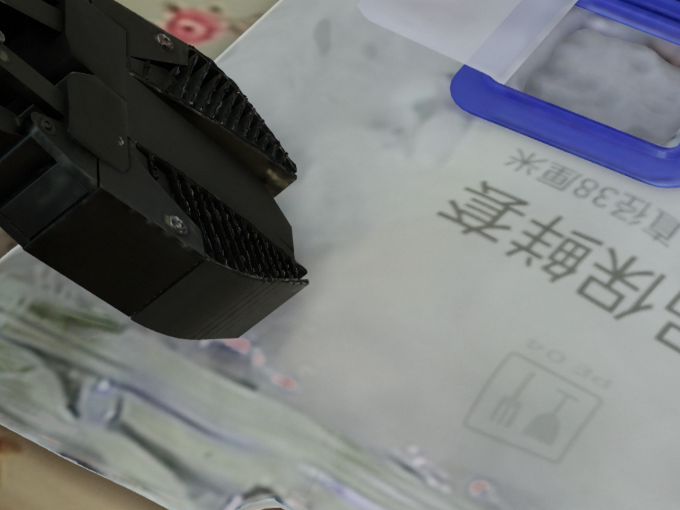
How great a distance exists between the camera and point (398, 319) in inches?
33.16

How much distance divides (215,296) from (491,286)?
8.0 centimetres

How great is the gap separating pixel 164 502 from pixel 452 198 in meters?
0.11

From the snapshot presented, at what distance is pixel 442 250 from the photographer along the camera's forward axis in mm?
855

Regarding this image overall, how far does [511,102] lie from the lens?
0.89 m

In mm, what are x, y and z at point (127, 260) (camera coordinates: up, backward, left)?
(-1, -793, 49)

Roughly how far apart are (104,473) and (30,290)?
6.3 cm

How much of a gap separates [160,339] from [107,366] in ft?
0.05

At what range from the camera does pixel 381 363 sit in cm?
83.6

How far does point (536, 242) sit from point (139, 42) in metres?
0.11

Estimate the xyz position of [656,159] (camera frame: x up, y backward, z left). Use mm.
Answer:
(24, -879, -81)

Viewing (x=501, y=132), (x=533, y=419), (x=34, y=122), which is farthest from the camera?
(x=501, y=132)

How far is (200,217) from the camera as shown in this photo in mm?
802

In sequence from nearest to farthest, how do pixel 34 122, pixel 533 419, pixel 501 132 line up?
pixel 34 122 → pixel 533 419 → pixel 501 132

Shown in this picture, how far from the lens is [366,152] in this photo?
88.7 cm

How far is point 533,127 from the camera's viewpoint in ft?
2.91

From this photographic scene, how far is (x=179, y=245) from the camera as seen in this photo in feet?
2.59

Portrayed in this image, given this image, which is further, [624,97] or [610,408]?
[624,97]

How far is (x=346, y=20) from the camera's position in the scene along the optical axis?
92.1 centimetres

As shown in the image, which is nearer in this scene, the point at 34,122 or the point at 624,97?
the point at 34,122

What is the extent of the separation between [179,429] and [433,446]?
0.204ft

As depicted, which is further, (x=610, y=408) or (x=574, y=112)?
(x=574, y=112)

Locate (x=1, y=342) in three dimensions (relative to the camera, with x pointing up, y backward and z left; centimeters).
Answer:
(-2.2, -86.2, 8.5)
